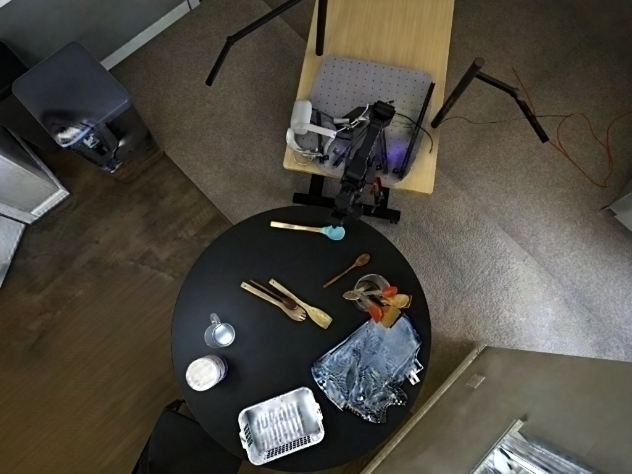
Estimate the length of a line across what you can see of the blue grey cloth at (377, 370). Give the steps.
True size ≈ 43.4 cm
Edges: (333, 404), (420, 338)
Size in pixels = sqrt((420 - 333)^2 + (404 - 338)^2) = 109 px
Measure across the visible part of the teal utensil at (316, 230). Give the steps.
True size ≈ 29.9 cm
Edges: (270, 224), (344, 234)
Size in pixels = sqrt((344 - 270)^2 + (234 - 224)^2) = 75 px
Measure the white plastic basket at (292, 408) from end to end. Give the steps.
True size ≈ 30.3 cm
Edges: (241, 440), (320, 410)
Size in pixels = sqrt((320 - 241)^2 + (440 - 410)^2) = 85 px
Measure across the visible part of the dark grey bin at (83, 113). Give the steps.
True size ≈ 39.7 cm
Edges: (59, 144), (123, 87)
Size in pixels = sqrt((123 - 59)^2 + (144 - 87)^2) = 86 px
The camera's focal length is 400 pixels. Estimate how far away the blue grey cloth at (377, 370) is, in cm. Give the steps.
Depth = focal length * true size / size in pixels = 400 * 43.4 / 109 = 159.3 cm
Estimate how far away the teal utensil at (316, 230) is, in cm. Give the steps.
Depth = focal length * true size / size in pixels = 400 * 29.9 / 75 = 159.5 cm
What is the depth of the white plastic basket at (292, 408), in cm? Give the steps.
Depth = focal length * true size / size in pixels = 400 * 30.3 / 85 = 142.6 cm
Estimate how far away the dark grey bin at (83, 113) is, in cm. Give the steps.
Depth = focal length * true size / size in pixels = 400 * 39.7 / 86 = 184.7 cm
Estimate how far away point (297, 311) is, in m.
1.651
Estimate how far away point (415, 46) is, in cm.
198.2
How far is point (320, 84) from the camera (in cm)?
190.1
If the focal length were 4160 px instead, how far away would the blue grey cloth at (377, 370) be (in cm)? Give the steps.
Depth = focal length * true size / size in pixels = 4160 * 43.4 / 109 = 1656.4 cm
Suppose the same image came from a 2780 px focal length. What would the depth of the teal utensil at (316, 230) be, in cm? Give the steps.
Depth = focal length * true size / size in pixels = 2780 * 29.9 / 75 = 1108.3 cm
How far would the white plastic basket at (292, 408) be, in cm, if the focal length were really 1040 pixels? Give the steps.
Depth = focal length * true size / size in pixels = 1040 * 30.3 / 85 = 370.7 cm
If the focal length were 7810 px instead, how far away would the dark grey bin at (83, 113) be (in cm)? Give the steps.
Depth = focal length * true size / size in pixels = 7810 * 39.7 / 86 = 3605.3 cm
